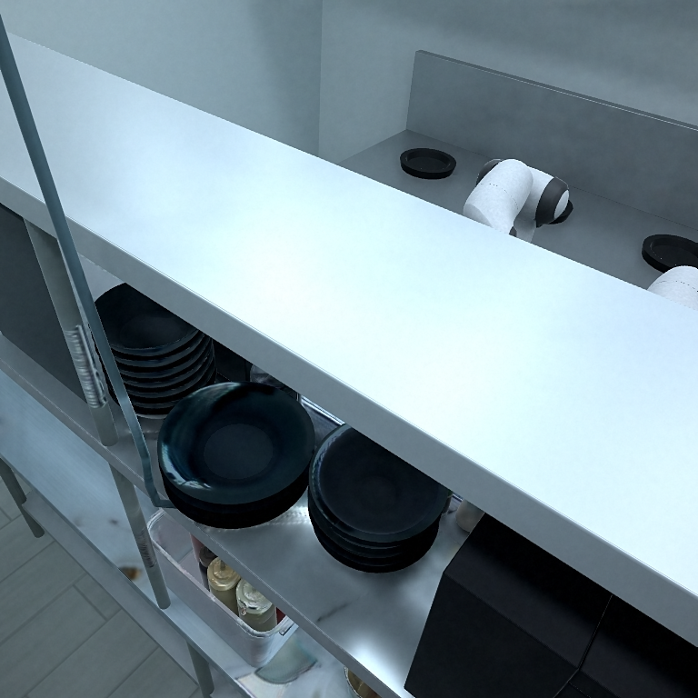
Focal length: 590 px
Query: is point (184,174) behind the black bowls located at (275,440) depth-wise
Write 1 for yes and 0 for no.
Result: 0
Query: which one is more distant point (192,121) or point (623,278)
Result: point (623,278)
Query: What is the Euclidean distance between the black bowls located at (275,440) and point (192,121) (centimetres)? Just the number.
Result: 43.1
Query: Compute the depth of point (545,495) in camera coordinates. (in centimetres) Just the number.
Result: 35.3
